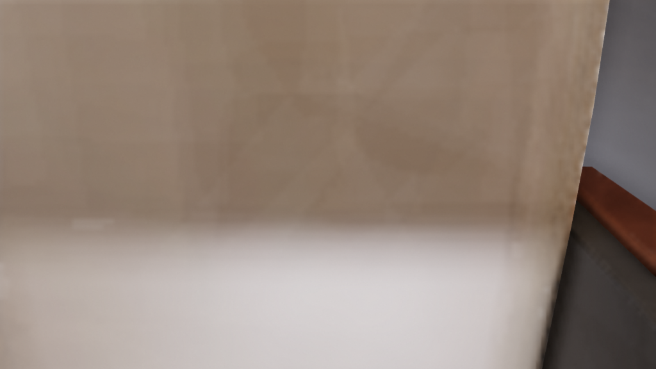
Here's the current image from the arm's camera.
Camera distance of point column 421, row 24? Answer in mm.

About 42 mm

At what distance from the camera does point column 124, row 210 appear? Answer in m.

About 0.05 m

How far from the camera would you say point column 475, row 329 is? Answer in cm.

About 5 cm

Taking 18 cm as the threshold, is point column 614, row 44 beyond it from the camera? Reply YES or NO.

NO

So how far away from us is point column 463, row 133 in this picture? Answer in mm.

About 45 mm

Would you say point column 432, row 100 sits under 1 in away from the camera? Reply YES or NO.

NO

